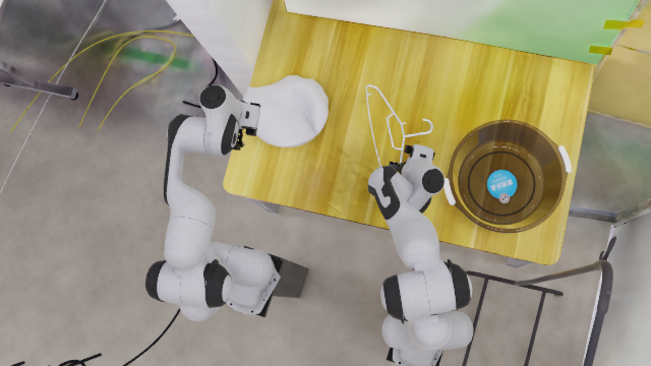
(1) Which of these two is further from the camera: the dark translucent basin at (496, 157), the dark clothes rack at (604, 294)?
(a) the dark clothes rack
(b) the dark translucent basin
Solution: (b) the dark translucent basin
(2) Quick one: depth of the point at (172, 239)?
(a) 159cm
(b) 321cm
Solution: (a) 159cm
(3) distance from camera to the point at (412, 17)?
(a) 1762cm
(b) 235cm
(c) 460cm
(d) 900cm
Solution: (b) 235cm
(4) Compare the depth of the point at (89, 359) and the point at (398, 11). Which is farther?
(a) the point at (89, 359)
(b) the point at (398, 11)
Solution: (a) the point at (89, 359)
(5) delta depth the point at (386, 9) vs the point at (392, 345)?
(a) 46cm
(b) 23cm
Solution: (a) 46cm
